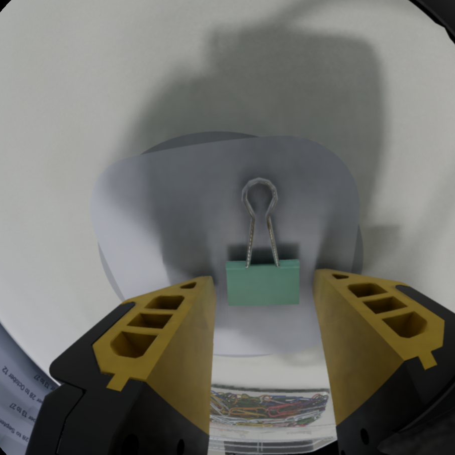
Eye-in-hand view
For alignment with the spot at 81,188, would you move the gripper left or right?
A: right
B: left
=> B
For alignment with the spot at 14,138, would you move the gripper left or right?
A: right
B: left
=> B
For alignment with the spot at 178,220, would you move the gripper left or right?
A: right
B: left
=> B
Can you tell how far the spot at 178,220 is from the camera?
A: 5 inches
B: 2 inches
C: 3 inches
D: 1 inch
=> C
